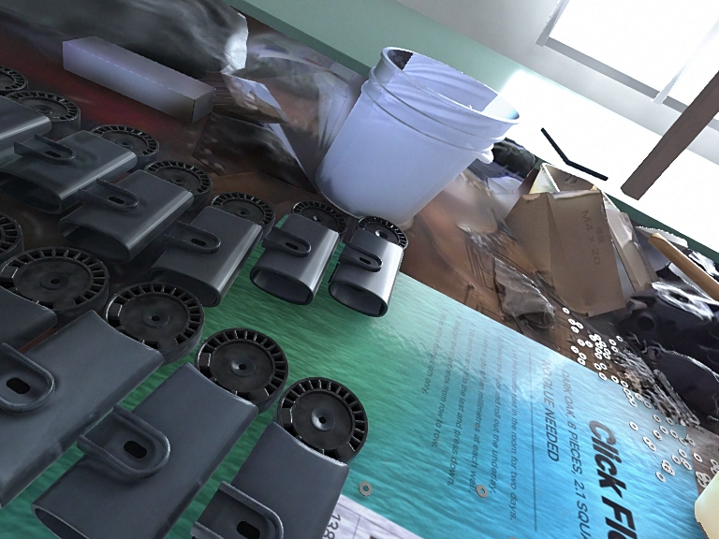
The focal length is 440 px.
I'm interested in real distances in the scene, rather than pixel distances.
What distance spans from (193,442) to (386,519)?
0.134 meters

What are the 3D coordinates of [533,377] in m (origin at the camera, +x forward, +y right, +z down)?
(0.445, 0.176, 0.110)

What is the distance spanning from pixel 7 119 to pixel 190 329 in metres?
0.275

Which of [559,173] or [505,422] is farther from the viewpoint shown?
[559,173]

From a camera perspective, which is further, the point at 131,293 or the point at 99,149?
the point at 99,149

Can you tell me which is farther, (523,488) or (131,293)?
(523,488)

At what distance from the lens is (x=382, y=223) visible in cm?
53.3

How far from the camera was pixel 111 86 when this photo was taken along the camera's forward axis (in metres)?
0.563

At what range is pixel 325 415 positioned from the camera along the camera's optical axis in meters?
0.304

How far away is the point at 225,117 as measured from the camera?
622mm

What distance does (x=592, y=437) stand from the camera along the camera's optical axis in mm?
412

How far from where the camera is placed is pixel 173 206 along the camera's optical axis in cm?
39.3

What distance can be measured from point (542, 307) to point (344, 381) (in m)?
0.285

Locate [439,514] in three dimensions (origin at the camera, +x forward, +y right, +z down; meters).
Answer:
(0.298, 0.054, 0.167)

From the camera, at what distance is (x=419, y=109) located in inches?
17.41

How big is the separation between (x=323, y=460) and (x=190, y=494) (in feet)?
0.242

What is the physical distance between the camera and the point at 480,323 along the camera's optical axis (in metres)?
0.482
